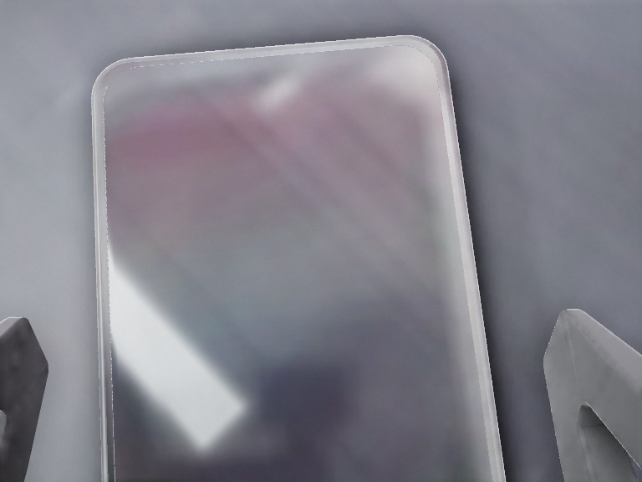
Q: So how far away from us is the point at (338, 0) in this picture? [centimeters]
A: 15.0 cm
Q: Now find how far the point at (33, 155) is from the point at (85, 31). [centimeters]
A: 3.3 cm
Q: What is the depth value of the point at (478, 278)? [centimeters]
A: 13.8 cm
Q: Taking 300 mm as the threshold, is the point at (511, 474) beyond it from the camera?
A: no
